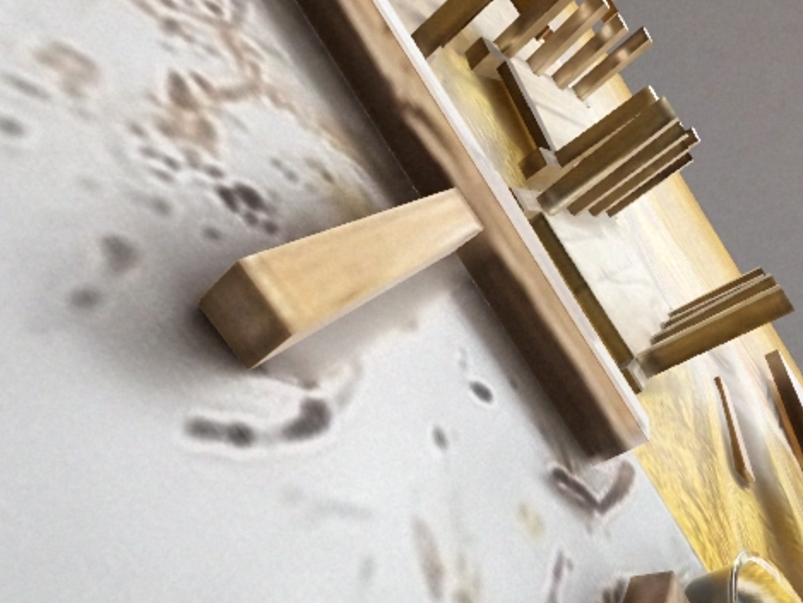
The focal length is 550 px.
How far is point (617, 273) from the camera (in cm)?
27.1
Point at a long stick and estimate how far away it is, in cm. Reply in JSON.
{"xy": [596, 417], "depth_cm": 13.6}
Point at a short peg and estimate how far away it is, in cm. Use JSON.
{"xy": [353, 256], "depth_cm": 8.6}
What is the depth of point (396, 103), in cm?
13.2
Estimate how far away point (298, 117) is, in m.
0.11
